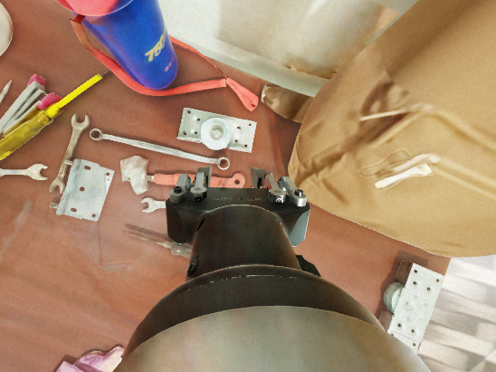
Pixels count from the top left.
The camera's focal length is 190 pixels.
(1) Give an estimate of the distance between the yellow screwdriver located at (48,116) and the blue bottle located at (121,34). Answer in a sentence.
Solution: They're about 20.3cm apart.
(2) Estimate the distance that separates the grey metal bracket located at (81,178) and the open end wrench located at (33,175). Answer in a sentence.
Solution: That's roughly 6.8cm.
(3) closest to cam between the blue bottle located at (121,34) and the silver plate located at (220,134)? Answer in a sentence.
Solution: The blue bottle is closer.
